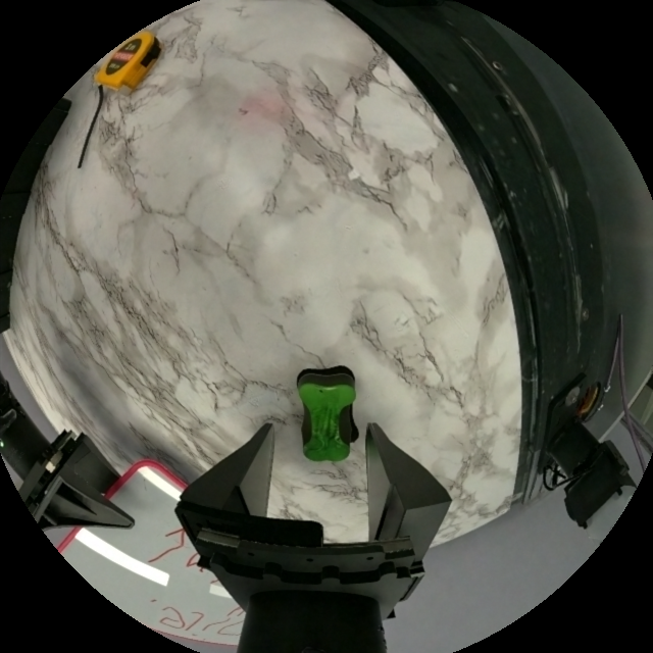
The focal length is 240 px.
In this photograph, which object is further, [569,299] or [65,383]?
[65,383]

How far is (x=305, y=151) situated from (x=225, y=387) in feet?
0.551

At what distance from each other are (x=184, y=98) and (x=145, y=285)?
5.52 inches

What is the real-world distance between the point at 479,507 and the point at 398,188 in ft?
1.493

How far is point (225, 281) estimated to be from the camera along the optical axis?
0.457ft

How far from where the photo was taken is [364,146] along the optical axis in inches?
4.40

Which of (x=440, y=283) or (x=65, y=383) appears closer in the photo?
(x=440, y=283)

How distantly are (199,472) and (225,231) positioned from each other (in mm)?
250

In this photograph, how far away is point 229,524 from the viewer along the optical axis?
6.3 cm

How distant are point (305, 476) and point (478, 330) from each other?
7.95 inches

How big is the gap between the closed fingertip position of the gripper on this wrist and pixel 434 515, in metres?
0.090

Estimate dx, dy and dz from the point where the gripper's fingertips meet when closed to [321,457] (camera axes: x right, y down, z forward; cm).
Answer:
(0.2, 2.0, 1.8)

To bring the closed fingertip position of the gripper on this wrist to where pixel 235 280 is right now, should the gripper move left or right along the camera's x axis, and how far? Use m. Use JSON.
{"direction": "left", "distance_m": 0.051}

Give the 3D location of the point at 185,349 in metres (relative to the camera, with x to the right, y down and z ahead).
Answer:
(-0.104, 0.017, 0.156)

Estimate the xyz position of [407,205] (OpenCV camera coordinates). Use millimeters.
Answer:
(48, -71, 124)

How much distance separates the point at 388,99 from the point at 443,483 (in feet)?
1.178

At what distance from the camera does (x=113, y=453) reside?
217mm

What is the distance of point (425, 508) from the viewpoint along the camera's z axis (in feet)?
0.225

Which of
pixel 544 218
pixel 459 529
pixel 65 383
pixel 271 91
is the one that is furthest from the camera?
pixel 459 529

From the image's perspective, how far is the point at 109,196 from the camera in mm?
112

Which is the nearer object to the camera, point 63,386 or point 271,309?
point 271,309

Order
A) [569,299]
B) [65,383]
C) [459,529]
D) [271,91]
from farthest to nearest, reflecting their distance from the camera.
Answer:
1. [459,529]
2. [65,383]
3. [569,299]
4. [271,91]

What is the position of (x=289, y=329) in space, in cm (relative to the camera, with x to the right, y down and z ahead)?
(-2.3, 0.2, 15.1)

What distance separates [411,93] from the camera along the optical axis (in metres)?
0.095

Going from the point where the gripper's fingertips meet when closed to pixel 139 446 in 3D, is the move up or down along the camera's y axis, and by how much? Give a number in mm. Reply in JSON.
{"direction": "down", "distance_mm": 64}

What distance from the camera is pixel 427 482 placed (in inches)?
3.26

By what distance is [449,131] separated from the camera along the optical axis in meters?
0.113
